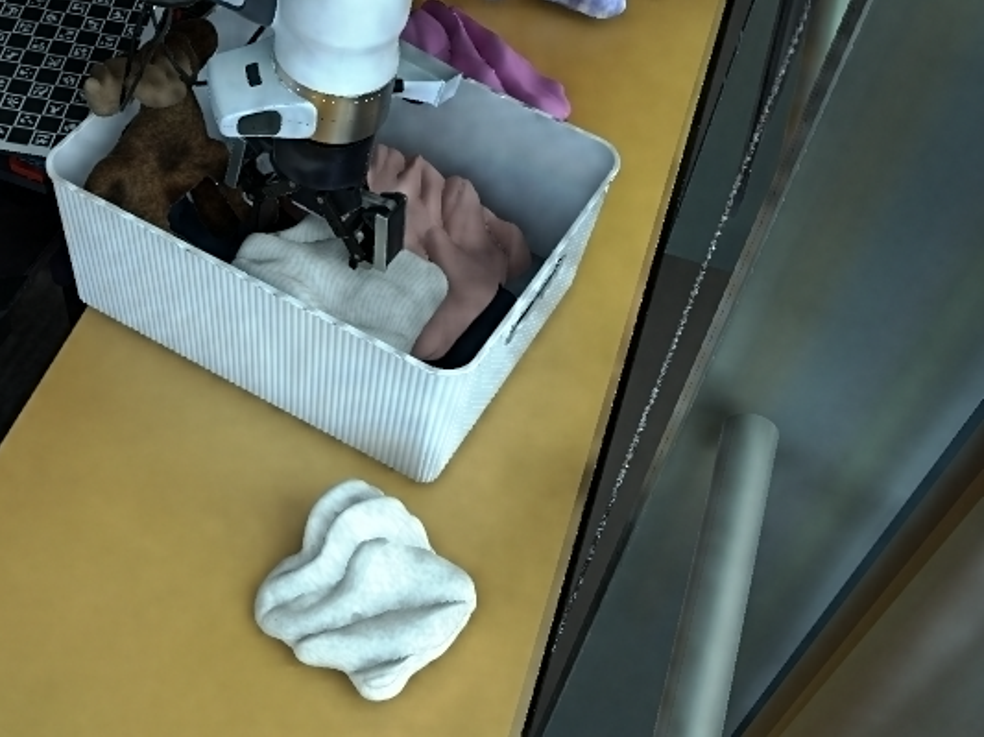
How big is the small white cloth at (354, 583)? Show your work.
Physical size ≈ 13.0 cm
Edges: (301, 548), (448, 646)
Size in pixels = √((448 - 301)² + (646 - 548)²) = 177 px
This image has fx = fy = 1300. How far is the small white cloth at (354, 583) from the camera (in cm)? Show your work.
Depth = focal length · physical size / size in pixels = 1300 · 13.0 / 177 = 95.5 cm
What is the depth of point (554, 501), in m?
1.047
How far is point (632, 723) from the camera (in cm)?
129.9
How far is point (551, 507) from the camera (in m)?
1.043
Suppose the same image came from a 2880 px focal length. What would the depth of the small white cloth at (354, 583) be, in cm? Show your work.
Depth = focal length · physical size / size in pixels = 2880 · 13.0 / 177 = 211.5 cm
